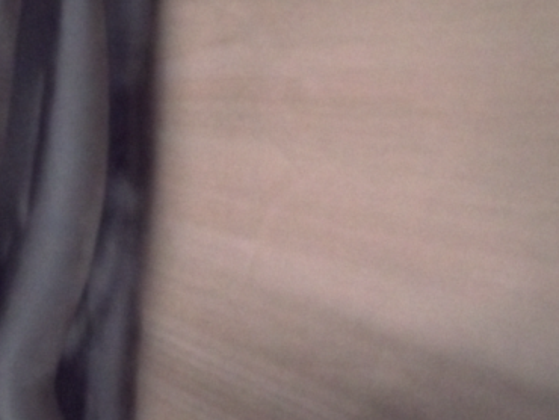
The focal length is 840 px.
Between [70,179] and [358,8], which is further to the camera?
[70,179]

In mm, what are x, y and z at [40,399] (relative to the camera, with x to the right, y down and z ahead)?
(-61, 48, 208)

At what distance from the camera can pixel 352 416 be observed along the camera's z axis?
0.158m

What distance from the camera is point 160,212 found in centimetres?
20.3

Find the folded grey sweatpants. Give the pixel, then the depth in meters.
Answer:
(33,213), 0.199 meters

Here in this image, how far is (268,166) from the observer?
171 millimetres

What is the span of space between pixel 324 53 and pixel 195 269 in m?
0.062

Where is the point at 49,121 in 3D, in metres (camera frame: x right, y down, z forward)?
(-0.053, -0.021, 0.193)

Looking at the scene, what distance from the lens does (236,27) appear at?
17.5 cm

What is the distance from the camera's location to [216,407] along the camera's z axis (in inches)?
7.56

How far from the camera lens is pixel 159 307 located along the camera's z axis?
0.208 metres

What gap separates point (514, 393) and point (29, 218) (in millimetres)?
122

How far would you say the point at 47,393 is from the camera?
20.9cm

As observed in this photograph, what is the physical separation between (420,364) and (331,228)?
30 millimetres

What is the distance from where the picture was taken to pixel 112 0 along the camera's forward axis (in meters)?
0.195

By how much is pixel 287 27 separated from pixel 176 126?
4.3 cm
